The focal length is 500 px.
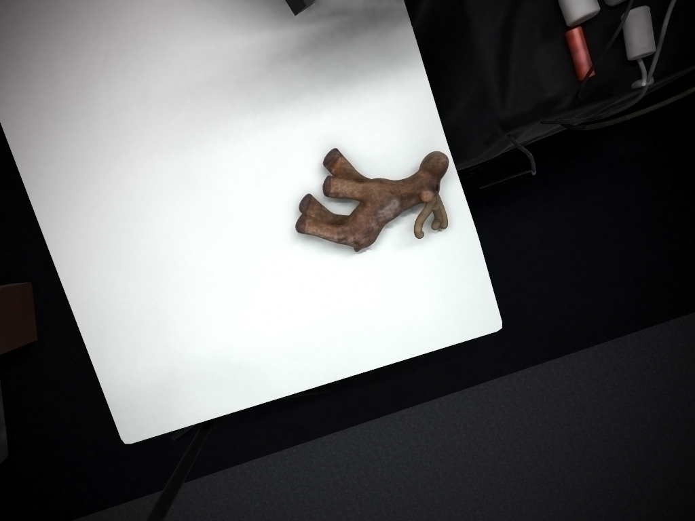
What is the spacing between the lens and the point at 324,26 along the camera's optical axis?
2.370ft

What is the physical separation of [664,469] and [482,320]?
1.304m

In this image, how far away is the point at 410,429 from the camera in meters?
1.539

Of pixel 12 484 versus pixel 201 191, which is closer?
pixel 201 191

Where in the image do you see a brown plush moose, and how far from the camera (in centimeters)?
(382, 193), 68.2 centimeters

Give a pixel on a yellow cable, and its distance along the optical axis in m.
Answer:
(662, 103), 0.763 m

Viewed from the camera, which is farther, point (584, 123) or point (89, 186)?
point (584, 123)

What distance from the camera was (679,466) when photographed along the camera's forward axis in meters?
1.603

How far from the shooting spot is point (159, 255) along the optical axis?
2.388ft

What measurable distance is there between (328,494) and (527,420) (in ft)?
2.179

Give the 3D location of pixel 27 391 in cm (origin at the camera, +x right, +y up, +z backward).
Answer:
(-93.8, -38.5, -145.7)

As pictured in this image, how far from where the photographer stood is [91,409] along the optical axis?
57.95 inches

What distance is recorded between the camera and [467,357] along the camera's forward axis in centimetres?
153.4

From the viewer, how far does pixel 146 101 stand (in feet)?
2.340

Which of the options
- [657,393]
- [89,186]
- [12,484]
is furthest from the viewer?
[657,393]

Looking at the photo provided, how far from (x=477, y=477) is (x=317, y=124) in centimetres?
129.6

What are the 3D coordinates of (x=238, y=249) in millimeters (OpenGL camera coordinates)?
(-161, 16, -735)

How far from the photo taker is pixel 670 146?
153.3 centimetres

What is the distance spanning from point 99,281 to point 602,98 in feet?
2.529
